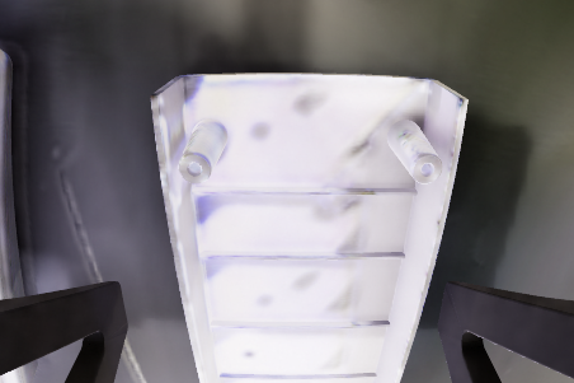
[request] With depth held fixed, what translation aligns the gripper with the long white plastic shell at (x=269, y=167)?
[reply] 0.00 metres left; 0.03 metres up
[request] Which way must you shift to be aligned with the spot at pixel (x=377, y=300): left or right?
[reply] right
[request] Give me the depth of the long white plastic shell at (x=269, y=167).
[reply] 0.10 metres
